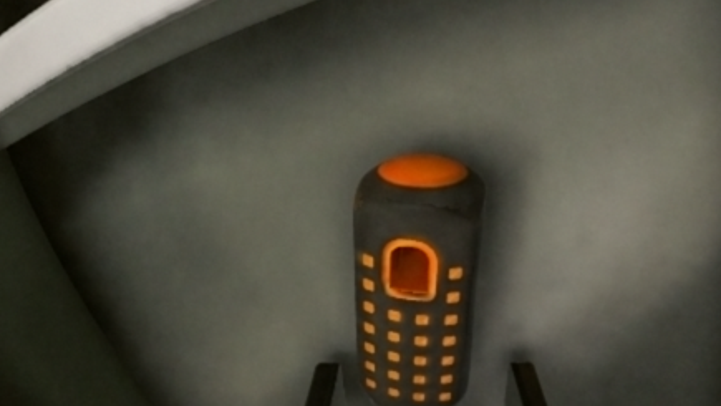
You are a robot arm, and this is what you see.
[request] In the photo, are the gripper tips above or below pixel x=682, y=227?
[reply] Below
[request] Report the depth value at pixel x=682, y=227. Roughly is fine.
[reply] 13 centimetres
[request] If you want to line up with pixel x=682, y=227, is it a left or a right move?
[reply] Right
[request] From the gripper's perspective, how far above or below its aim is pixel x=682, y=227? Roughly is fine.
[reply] 4 centimetres up
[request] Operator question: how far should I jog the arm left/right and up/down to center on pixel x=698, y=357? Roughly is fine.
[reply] 10 centimetres right and 1 centimetre down
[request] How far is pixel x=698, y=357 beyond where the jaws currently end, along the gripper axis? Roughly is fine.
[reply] 1 centimetre
